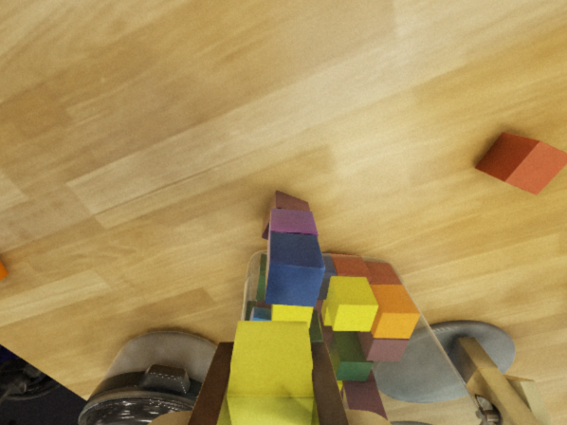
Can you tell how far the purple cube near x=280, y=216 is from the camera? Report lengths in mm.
141 mm

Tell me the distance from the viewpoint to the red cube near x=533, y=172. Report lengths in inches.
5.7 in

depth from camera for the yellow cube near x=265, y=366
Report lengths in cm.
7.7 cm

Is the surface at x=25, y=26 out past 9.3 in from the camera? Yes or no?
no

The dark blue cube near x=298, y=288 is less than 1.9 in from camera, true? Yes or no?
no

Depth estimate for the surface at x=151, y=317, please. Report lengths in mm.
233 mm

